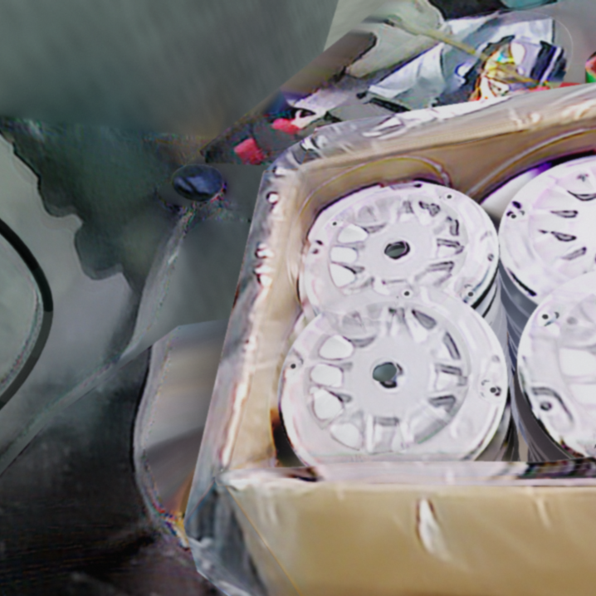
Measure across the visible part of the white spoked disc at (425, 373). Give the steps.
Real size ≈ 13.8 cm
Edges: (279, 377), (507, 371)
Size in pixels = √((507 − 279)² + (377 − 371)²) = 228 px
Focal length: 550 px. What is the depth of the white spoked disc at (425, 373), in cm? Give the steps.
Distance = focal length × real size / size in pixels = 550 × 13.8 / 228 = 33.3 cm
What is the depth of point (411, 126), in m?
0.438
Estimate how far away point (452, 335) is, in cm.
33.6
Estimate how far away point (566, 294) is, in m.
0.327
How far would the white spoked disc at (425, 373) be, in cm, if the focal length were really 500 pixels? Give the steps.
Distance = focal length × real size / size in pixels = 500 × 13.8 / 228 = 30.3 cm
